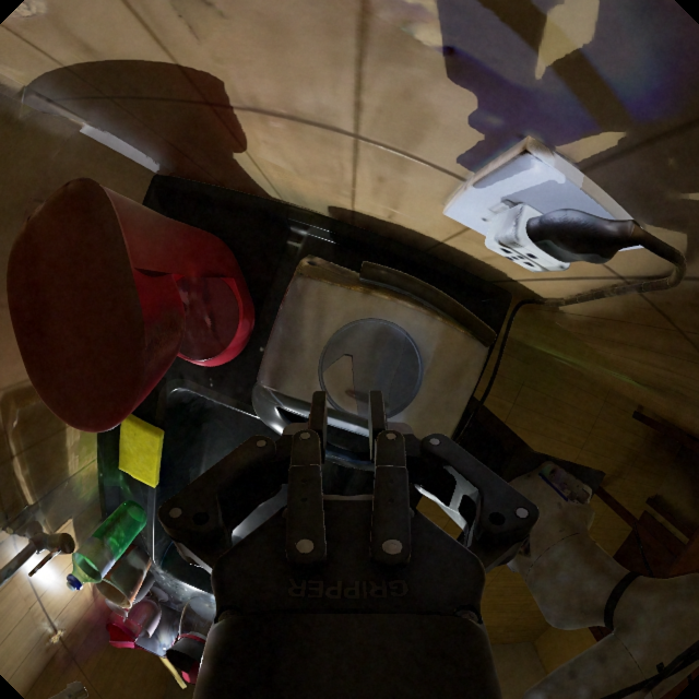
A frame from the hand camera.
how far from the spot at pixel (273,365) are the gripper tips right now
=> 17.2 cm.
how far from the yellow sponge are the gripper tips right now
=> 41.6 cm.
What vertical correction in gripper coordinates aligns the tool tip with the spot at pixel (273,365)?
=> Down: 4.7 cm.
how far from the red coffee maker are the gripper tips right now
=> 15.4 cm.
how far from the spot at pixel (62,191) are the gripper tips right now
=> 24.3 cm.
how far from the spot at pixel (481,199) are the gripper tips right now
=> 13.4 cm.
